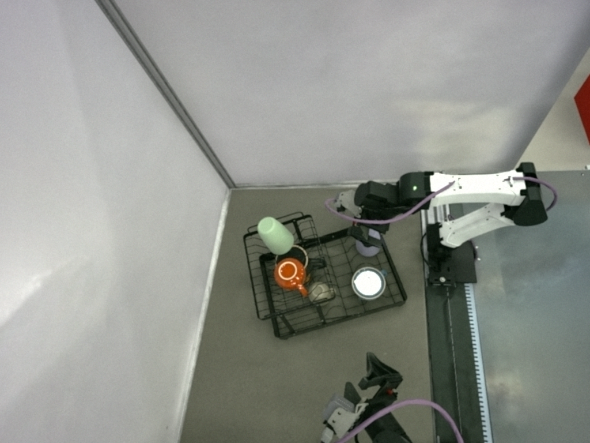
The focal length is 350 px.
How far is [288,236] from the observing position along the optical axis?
0.97 meters

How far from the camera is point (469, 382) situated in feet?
3.04

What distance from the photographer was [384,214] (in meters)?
0.85

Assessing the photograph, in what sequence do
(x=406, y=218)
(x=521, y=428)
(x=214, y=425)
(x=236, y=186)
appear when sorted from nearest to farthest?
(x=521, y=428) < (x=214, y=425) < (x=406, y=218) < (x=236, y=186)

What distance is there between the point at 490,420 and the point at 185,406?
864 mm

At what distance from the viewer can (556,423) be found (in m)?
0.86

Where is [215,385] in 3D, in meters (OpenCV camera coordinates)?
(-0.244, 0.504, 1.065)

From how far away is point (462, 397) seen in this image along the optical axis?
0.92 metres

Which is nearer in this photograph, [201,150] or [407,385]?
[407,385]

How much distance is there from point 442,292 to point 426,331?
128mm

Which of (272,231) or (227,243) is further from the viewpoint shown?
(227,243)

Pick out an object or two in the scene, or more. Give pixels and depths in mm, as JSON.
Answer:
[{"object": "black dish rack", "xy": [305, 243], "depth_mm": 1146}, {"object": "light green cup", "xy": [285, 241], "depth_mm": 965}, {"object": "orange cup", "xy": [288, 272], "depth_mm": 907}]

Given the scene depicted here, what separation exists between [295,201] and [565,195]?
87.9 cm

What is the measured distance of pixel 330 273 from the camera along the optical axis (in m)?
1.15

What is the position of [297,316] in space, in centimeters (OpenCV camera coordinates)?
(0.8, 30.5, 110.5)

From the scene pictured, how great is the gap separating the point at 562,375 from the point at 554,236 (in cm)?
39.6

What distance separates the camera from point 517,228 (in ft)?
3.55

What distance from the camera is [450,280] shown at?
40.87 inches
